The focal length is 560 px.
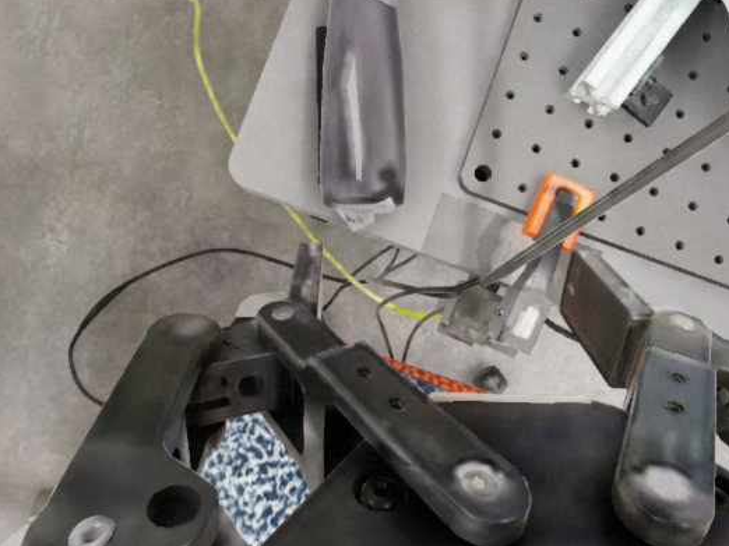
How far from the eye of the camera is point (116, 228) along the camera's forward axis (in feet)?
3.493

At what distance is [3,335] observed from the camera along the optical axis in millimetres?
1050

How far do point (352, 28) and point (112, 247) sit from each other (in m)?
0.903

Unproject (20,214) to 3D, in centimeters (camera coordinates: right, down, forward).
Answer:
(-65.8, -11.2, 105.6)

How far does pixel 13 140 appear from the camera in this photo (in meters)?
1.057

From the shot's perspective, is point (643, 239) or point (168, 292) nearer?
point (643, 239)

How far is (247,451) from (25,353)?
2.625 ft

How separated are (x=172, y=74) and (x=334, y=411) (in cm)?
112.2

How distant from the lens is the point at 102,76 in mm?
1069

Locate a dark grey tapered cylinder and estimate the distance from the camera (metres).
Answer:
(366, 39), 0.302 metres

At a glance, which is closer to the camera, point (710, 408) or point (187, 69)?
point (710, 408)

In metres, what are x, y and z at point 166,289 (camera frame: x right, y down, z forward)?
(-0.379, 0.032, 1.068)

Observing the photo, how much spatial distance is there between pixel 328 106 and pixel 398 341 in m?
0.818

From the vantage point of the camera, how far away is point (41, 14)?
3.493ft

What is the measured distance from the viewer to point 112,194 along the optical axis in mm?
1065

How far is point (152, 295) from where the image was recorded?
1.066 m

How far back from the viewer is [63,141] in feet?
3.485

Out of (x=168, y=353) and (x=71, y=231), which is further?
(x=71, y=231)
